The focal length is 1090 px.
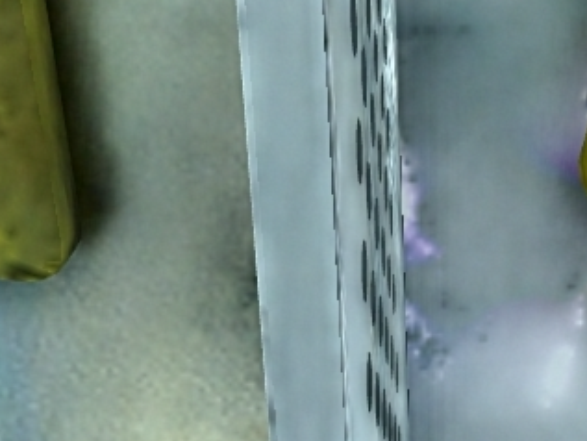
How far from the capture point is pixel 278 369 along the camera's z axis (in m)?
0.097

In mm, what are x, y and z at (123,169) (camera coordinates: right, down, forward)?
(-31, -9, 208)

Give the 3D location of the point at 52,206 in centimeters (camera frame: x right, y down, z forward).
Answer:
(-4.0, -0.2, 19.0)

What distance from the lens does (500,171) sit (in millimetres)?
206

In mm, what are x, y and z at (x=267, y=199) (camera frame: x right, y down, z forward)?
(-2, -2, 93)

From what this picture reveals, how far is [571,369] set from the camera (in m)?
0.216

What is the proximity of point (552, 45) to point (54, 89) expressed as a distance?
89 mm

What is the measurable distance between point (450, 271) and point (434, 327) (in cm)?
1.2

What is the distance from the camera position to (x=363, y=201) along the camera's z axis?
123 millimetres

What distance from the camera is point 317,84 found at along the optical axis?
0.299ft

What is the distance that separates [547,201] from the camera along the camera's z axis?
0.681ft

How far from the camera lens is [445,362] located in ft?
0.708

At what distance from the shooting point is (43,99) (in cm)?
18.8

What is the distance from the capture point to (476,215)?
8.21 inches
